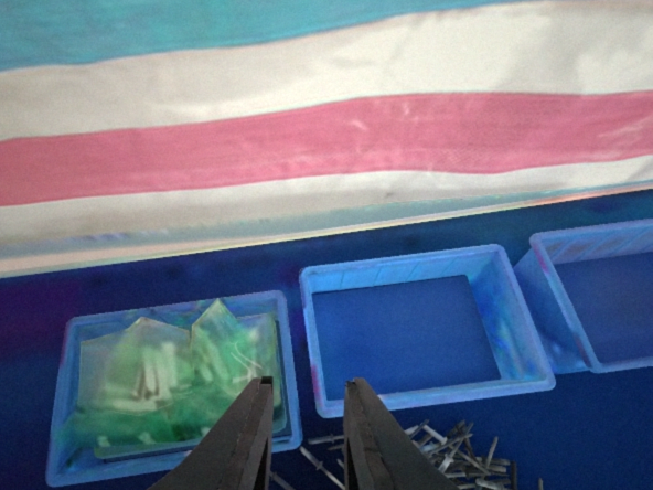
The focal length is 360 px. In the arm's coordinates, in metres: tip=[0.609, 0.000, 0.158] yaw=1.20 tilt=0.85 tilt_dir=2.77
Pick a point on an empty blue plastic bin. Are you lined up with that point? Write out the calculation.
Empty blue plastic bin: pixel (406, 331)
Spot straight below the gripper: (309, 407)
Error right in the picture ≈ 0.075 m
Error up in the picture ≈ 0.056 m
Picture right, in the arm's axes = (cos(yaw), sin(yaw)) = (cos(1.20), sin(1.20)) = (0.362, 0.932)
Picture up, in the arm's axes = (-sin(yaw), cos(yaw)) = (-0.932, 0.362)
Move = error right × picture right + error up × picture up = 0.075 × (0.362, 0.932) + 0.056 × (-0.932, 0.362) = (-0.025, 0.090) m
Target = tip + move = (0.609, 0.000) + (-0.025, 0.090) = (0.584, 0.090) m
Distance to move = √((-0.025)² + 0.090²) = 0.093 m
Lined up (within 0.02 m)? 0.093 ≥ 0.02, so no
